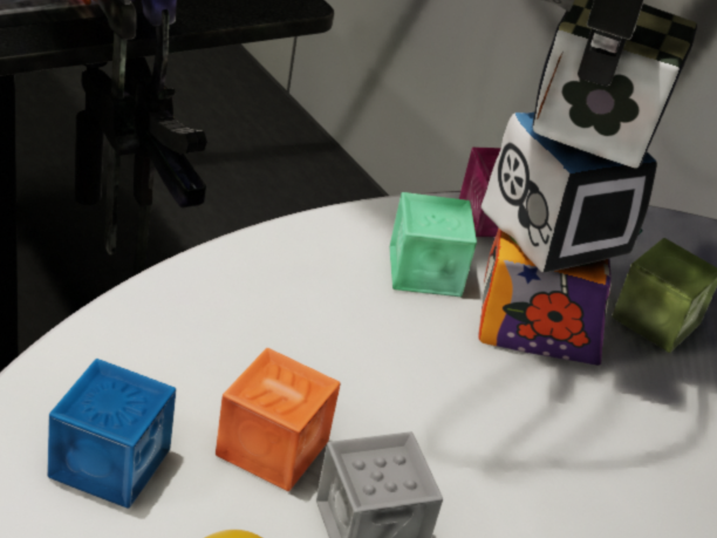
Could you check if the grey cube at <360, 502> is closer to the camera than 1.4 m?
yep

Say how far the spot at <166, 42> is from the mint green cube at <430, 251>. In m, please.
0.269

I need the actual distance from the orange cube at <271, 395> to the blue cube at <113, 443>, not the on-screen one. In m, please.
0.099

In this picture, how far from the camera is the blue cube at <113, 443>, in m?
0.701

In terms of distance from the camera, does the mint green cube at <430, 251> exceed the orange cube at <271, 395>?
yep

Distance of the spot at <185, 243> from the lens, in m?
2.148

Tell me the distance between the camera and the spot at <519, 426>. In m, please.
0.833

